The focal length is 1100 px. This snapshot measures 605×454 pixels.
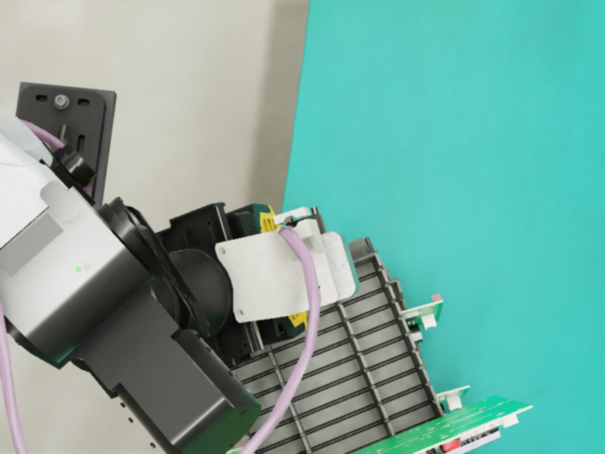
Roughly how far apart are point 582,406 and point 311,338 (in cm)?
40.7

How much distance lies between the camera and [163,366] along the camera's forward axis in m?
0.58

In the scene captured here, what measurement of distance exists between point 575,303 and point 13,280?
1.731ft

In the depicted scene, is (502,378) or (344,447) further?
(502,378)

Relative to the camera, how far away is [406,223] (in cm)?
92.3

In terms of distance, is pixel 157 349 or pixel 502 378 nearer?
pixel 157 349

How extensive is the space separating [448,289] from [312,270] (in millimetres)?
337

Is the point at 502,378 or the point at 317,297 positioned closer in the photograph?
the point at 317,297

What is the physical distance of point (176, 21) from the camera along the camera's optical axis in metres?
1.68

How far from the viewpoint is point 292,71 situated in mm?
1668

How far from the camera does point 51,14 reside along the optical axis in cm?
168.1

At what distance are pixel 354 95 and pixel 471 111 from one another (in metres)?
0.10

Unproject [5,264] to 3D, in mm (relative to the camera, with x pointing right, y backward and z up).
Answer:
(-145, -536, -18)

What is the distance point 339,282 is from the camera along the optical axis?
667mm

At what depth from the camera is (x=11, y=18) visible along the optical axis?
5.509 feet

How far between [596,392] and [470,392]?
104 millimetres

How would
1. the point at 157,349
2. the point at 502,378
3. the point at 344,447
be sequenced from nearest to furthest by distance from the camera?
the point at 157,349 → the point at 344,447 → the point at 502,378

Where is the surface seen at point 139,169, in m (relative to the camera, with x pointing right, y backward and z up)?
(-0.245, -1.643, 0.086)

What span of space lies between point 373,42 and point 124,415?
2.738ft

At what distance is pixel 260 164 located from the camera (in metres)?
1.65

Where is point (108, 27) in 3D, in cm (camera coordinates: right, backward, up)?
(-29.7, -167.8, 30.5)

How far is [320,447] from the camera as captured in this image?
80.6 cm

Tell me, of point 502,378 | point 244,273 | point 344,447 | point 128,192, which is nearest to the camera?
point 244,273
